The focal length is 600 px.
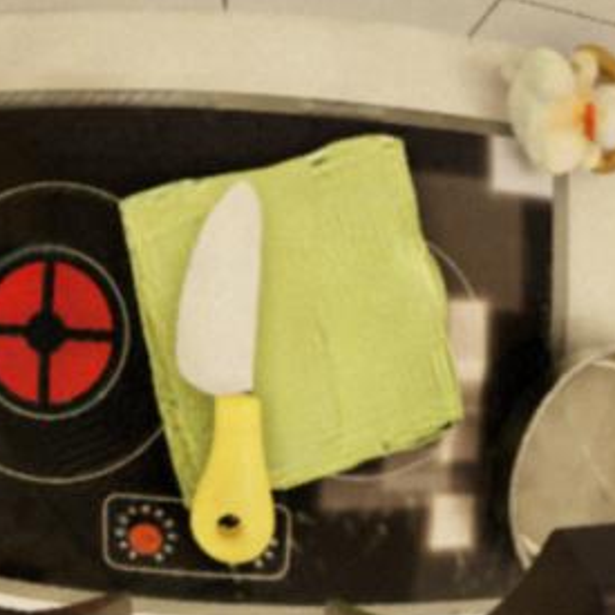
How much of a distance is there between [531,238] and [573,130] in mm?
44

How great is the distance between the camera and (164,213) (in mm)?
195

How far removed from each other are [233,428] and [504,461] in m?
0.096

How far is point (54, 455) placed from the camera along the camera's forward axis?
197 millimetres

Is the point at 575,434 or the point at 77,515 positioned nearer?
the point at 77,515

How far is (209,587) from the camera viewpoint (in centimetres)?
20.2

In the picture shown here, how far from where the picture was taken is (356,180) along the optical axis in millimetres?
203

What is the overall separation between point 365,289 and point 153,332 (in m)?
0.073

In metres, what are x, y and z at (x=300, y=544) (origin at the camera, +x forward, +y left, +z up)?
(0.206, 0.001, -0.086)

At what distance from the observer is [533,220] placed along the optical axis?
0.719 feet

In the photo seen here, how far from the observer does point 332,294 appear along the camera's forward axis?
20.2cm

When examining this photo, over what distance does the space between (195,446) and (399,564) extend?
0.090 meters

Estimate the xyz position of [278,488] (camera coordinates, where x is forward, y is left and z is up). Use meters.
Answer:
(0.198, 0.009, -0.062)

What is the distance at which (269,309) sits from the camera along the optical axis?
19.9 cm

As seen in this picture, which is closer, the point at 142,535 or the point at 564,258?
the point at 142,535

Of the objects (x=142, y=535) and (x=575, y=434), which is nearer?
(x=142, y=535)

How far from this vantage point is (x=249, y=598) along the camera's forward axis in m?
0.204

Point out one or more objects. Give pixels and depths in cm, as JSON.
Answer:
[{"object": "green cloth", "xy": [336, 273], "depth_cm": 20.2}, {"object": "silver container", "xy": [566, 437], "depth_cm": 21.7}, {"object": "yellow-handled knife", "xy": [226, 233], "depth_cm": 19.5}]
